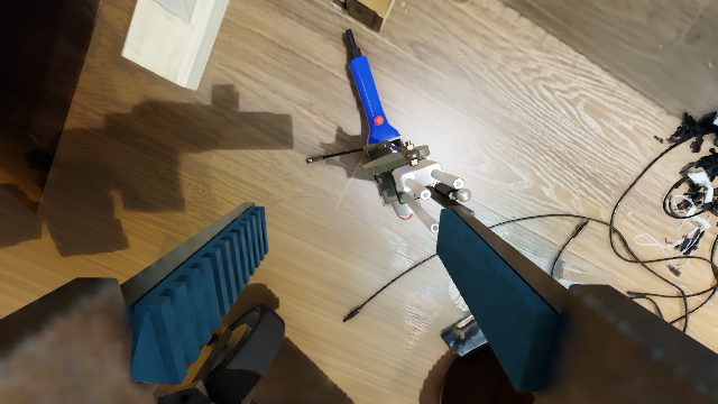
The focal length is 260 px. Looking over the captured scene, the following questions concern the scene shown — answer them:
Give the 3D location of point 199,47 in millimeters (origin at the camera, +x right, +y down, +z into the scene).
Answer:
(-214, -206, 354)

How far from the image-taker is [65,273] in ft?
1.49

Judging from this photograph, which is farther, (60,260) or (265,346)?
(60,260)

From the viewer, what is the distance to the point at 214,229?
0.07 meters

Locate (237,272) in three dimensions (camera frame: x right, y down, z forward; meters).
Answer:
(-0.030, 0.017, 0.065)

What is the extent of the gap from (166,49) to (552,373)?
47.1 centimetres

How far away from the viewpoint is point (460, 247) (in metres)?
0.07

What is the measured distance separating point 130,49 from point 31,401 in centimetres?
46.6

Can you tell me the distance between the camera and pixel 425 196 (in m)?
0.17

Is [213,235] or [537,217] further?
[537,217]

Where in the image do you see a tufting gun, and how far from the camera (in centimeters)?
(405, 183), 21.4 centimeters

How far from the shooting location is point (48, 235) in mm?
437

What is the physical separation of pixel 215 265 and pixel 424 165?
0.19 meters

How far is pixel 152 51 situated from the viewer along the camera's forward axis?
34.5 centimetres

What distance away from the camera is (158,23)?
33.8 cm

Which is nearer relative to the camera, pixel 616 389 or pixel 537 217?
pixel 616 389

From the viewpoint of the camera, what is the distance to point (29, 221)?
1.413 feet

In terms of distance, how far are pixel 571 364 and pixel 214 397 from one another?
0.40m
